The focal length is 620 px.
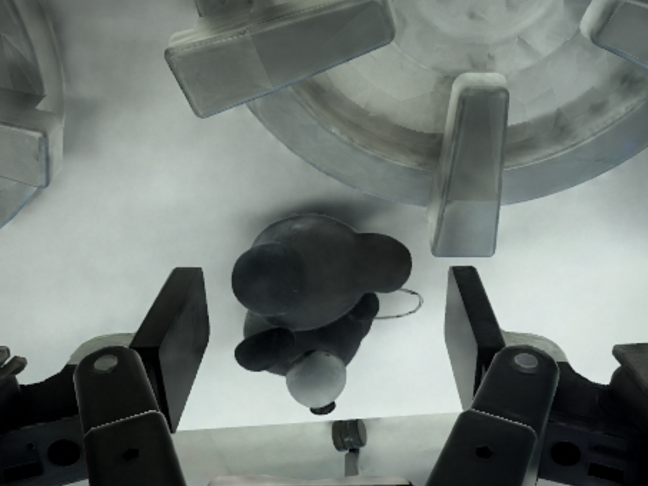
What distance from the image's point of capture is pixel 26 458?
112 millimetres

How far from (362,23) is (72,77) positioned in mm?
82

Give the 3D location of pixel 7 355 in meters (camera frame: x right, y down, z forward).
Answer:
(-0.056, 0.020, 0.112)

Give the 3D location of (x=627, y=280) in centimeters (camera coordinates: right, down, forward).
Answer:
(10.1, 1.3, 20.2)

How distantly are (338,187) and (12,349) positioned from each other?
5.55 inches

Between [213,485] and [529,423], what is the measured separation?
0.164 ft

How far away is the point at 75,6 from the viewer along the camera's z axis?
152 mm

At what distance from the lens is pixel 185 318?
0.463 ft

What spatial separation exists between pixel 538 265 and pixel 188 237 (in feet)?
0.371

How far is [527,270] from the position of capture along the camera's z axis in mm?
200

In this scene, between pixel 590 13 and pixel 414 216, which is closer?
pixel 590 13

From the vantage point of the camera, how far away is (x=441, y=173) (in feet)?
0.501

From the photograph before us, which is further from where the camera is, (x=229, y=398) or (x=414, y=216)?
(x=229, y=398)

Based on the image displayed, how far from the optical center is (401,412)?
252 millimetres

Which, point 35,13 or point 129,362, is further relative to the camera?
point 35,13

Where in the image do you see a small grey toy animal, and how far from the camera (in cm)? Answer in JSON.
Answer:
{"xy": [303, 309], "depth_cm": 16.8}

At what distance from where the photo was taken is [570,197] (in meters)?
0.181

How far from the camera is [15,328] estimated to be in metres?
0.226
